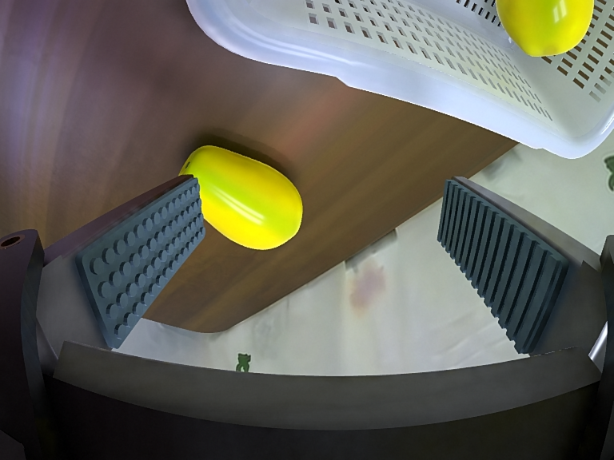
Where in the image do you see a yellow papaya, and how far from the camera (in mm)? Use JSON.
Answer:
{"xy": [227, 196], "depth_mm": 210}

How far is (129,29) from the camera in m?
0.149

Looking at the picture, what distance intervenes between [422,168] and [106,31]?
29.7cm

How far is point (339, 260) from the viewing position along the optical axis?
0.405 meters

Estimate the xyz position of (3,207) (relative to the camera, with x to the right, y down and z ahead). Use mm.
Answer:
(-347, -26, 231)

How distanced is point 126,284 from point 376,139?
240mm

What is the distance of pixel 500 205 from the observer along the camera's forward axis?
6.6 cm

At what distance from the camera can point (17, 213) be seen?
244 millimetres

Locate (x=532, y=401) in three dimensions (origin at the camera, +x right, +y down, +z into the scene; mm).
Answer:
(18, 14, 17)

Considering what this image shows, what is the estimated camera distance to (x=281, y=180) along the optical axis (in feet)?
0.775

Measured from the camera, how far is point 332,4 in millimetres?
112

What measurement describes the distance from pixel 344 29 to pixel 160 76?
0.477ft

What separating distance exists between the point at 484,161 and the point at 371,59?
10.14 inches

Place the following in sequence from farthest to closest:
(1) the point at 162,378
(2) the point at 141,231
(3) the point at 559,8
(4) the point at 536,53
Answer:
(4) the point at 536,53 → (3) the point at 559,8 → (2) the point at 141,231 → (1) the point at 162,378

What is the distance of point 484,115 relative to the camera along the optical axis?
121 millimetres

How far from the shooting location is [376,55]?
0.100m

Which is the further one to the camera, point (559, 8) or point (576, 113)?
point (576, 113)

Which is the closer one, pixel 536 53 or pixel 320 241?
pixel 536 53
